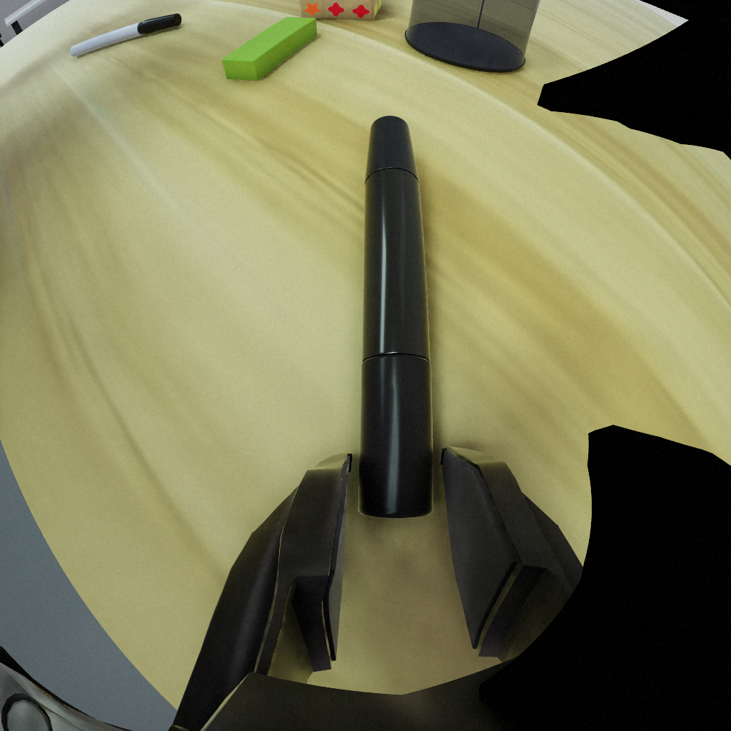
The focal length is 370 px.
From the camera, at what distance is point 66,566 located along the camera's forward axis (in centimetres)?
8.7

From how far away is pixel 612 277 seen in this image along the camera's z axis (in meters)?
0.125

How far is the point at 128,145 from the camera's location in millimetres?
147

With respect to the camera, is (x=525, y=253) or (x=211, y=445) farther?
(x=525, y=253)

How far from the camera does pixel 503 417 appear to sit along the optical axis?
108 millimetres

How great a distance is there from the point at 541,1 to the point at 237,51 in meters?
0.379

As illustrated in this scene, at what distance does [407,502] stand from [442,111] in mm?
175

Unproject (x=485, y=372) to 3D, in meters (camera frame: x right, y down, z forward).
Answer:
(0.037, 0.002, 0.112)

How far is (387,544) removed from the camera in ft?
0.315

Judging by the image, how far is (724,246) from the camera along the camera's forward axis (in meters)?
0.138

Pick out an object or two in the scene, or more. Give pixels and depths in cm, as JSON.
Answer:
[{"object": "green block", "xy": [264, 61], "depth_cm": 15.5}, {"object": "black marker pen", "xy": [407, 293], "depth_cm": 9.3}, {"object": "white marker pen", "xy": [102, 39], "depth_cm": 19.5}]

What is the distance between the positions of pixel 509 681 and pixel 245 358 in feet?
0.363

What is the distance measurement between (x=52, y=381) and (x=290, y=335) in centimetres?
9.7

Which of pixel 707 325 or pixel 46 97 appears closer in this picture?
pixel 707 325

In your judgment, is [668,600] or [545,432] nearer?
[668,600]

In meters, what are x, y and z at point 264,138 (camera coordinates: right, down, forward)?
(-0.046, -0.102, 0.144)

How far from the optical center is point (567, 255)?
127 millimetres

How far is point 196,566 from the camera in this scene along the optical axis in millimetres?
92
